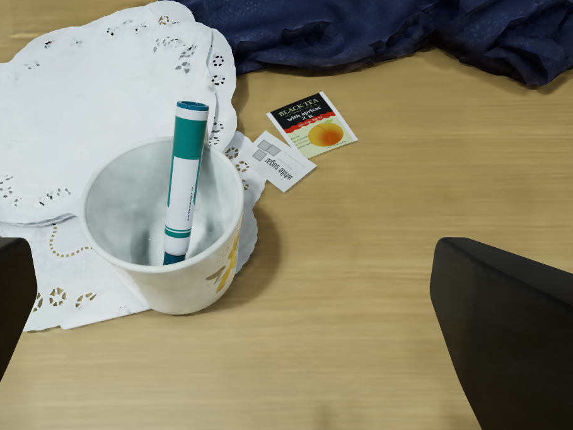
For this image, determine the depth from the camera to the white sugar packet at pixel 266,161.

approx. 403 mm

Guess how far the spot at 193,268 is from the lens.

approx. 264 mm

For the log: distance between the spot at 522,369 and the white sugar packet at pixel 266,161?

approx. 355 mm

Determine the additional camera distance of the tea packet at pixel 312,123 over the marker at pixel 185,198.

approx. 133 mm

